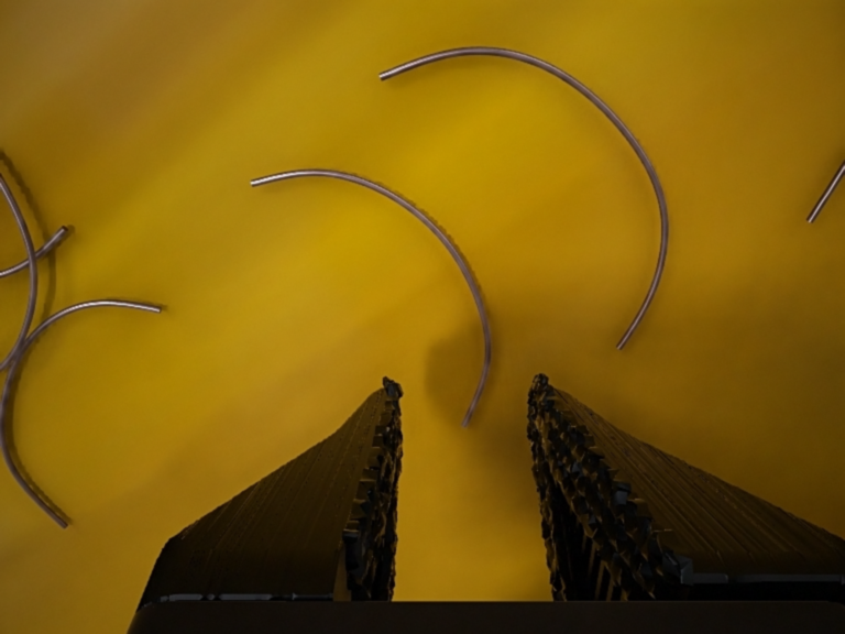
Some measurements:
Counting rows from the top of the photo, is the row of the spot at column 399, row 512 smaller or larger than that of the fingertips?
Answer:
larger
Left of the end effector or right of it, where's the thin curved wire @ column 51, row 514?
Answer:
left
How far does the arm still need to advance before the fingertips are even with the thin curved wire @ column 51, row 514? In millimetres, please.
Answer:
16
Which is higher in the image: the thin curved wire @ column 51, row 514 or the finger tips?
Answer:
the finger tips
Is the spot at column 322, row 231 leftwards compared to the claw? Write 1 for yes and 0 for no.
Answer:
1
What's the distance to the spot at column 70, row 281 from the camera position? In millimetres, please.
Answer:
158
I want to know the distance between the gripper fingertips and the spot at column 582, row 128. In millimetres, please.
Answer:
62
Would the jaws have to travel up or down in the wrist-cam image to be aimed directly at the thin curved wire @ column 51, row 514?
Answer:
down
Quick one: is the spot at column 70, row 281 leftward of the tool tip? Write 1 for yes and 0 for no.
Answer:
1
